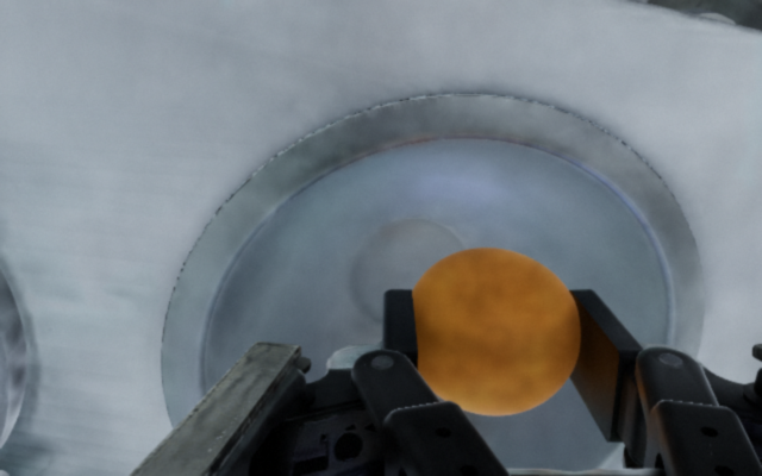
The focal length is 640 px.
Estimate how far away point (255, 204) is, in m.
0.16
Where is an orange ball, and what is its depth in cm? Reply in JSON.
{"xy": [494, 354], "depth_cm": 14.3}
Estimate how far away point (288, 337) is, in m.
0.24
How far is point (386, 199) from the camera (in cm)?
23.2
